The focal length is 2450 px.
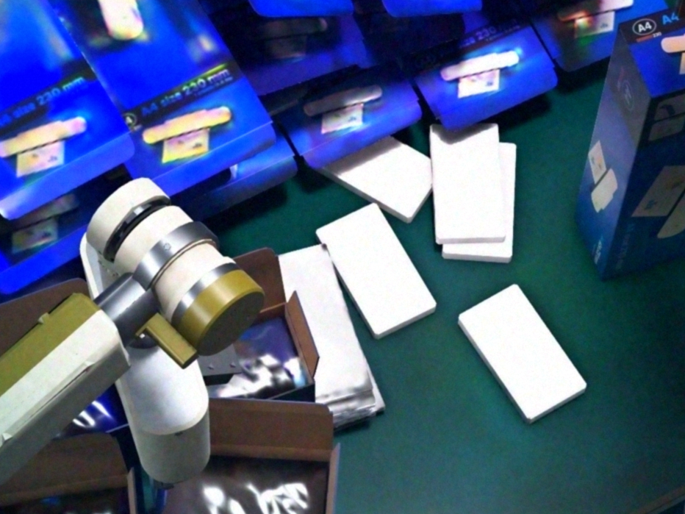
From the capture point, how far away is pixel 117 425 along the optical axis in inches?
72.15

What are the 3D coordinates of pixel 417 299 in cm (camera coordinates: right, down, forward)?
(6.9, 3.9, 224.0)

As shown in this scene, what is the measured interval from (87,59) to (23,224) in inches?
6.33

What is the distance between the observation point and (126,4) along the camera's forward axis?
6.781ft

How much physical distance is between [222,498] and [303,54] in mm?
487

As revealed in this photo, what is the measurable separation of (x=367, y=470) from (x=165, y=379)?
714 millimetres

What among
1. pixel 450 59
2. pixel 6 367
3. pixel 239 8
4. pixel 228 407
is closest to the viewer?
pixel 6 367

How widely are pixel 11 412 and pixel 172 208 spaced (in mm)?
148

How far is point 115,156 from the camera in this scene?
194.0 cm

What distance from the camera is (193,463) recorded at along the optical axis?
1531 mm

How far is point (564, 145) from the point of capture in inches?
91.68

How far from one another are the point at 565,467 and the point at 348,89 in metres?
0.404

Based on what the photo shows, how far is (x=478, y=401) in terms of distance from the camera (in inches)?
87.27

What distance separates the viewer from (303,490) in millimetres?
1809

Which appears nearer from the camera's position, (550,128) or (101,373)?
(101,373)

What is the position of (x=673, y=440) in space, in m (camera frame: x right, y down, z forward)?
(0.299, 0.166, 2.205)

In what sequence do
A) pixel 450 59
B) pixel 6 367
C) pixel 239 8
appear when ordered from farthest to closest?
pixel 450 59, pixel 239 8, pixel 6 367

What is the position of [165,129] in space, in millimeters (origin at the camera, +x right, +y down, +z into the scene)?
(-146, -106, 2019)

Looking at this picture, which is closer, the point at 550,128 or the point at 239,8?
the point at 239,8

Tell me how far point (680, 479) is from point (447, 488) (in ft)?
0.688

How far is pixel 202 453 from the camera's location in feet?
5.016

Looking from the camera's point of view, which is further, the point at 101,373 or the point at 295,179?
the point at 295,179

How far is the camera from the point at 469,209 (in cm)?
226.2
